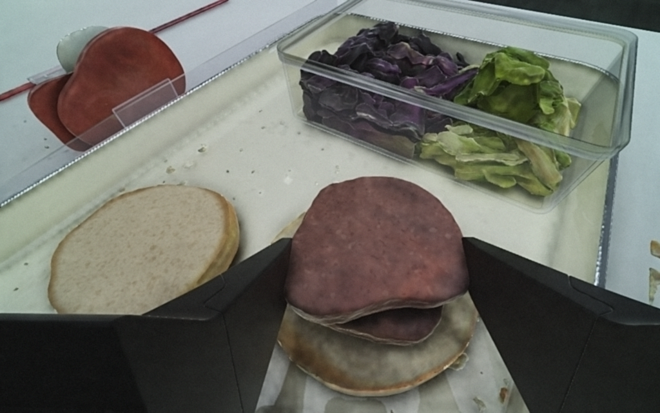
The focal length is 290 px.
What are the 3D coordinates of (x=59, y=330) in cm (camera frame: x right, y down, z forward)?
(-3.2, 1.5, 3.4)

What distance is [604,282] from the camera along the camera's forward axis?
0.366 feet

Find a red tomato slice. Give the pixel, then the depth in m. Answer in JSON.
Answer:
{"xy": [132, 69], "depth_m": 0.184}

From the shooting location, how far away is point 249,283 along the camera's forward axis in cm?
6.8

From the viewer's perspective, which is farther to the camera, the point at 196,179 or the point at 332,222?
the point at 196,179

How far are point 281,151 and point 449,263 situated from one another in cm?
13.7

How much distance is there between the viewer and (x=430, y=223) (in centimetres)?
10.5

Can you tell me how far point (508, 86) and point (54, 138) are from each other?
0.32 m

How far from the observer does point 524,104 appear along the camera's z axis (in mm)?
166

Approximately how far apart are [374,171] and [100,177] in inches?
6.63

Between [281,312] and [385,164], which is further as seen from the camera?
[385,164]

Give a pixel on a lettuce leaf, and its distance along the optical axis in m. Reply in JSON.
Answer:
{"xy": [519, 63], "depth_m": 0.159}

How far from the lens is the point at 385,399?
0.11m

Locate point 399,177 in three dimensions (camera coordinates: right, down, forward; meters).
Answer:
(0.044, -0.018, 0.181)

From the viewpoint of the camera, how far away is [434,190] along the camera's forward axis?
173mm

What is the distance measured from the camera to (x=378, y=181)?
118 mm

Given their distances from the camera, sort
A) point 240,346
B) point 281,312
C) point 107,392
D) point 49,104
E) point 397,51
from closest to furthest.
point 107,392 < point 240,346 < point 281,312 < point 49,104 < point 397,51

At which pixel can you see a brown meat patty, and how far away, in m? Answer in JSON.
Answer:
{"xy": [370, 267], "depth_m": 0.096}

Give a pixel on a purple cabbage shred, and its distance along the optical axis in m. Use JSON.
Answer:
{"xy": [450, 65], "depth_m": 0.218}

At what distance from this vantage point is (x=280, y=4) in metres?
0.38

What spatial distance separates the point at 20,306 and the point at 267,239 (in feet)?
0.39
